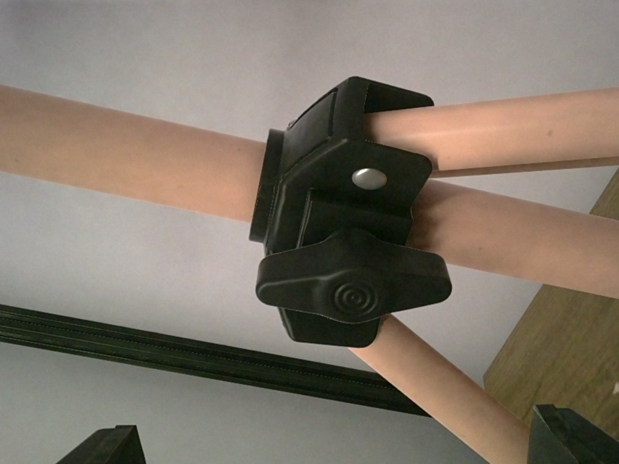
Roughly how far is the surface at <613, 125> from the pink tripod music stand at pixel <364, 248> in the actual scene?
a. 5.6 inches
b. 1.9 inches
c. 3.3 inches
b
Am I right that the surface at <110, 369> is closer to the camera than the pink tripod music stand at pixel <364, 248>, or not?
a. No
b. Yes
a
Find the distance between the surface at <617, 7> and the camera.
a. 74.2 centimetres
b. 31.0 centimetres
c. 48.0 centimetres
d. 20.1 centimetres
c
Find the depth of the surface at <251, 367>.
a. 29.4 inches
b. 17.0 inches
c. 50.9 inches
a
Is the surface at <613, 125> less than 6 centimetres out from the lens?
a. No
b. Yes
a
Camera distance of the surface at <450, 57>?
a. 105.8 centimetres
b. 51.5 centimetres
b
